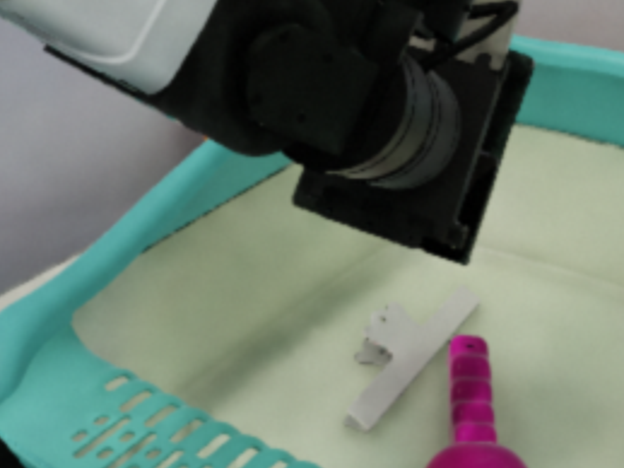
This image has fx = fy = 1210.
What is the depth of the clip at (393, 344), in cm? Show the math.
Physical size ≈ 4.0 cm
Endpoints: (370, 325), (423, 371)
Apparent size = sqrt((423 - 370)^2 + (371 - 325)^2) = 70 px
Depth = focal length * physical size / apparent size = 1210 * 4.0 / 70 = 69.1 cm
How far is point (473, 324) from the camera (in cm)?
76.0
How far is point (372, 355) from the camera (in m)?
0.715
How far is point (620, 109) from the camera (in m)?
0.782
